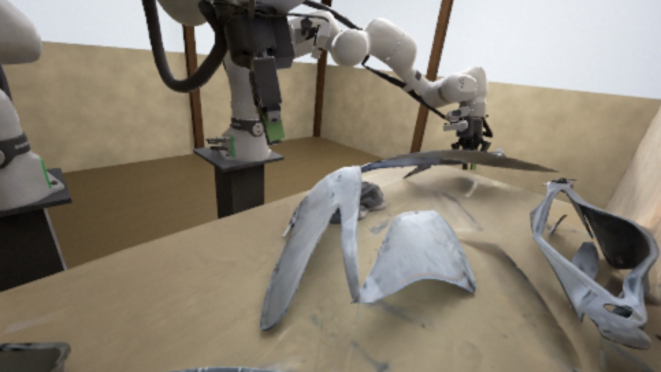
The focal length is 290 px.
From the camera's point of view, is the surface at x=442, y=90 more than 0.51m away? Yes.
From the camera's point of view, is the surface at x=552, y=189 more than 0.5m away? Yes.
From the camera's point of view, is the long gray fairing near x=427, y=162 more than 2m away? No.
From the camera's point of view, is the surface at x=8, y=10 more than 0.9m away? No.
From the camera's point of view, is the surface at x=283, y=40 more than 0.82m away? No.
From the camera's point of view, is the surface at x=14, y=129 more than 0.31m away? Yes.
